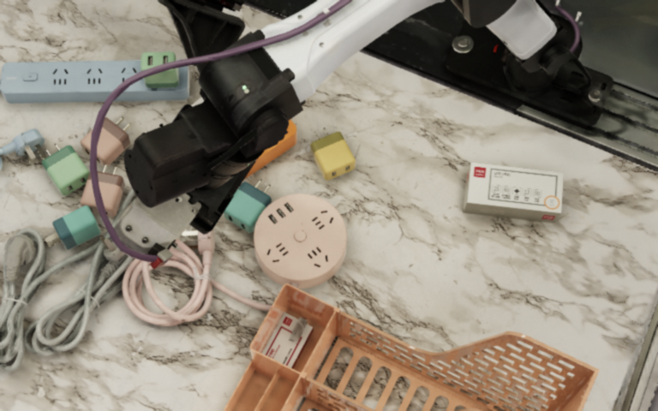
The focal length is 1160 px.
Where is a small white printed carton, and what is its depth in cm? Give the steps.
Pixel: (494, 192)
Opposite edges: (465, 187), (561, 197)
Apparent span = √((561 − 465)² + (197 − 187)²) = 97 px
Physical span ≈ 11.5 cm
Depth = focal length × physical span / apparent span = 1160 × 11.5 / 97 = 137.5 cm
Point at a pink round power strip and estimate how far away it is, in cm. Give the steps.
Pixel: (299, 235)
Opposite edges: (253, 241), (346, 241)
Apparent span = 346 − 253 = 93 px
Physical span ≈ 10.8 cm
Depth = focal length × physical span / apparent span = 1160 × 10.8 / 93 = 134.7 cm
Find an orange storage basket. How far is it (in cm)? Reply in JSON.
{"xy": [266, 378], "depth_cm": 130.5}
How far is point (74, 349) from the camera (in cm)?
131.9
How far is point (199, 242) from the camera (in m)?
1.336
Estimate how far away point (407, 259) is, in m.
1.368
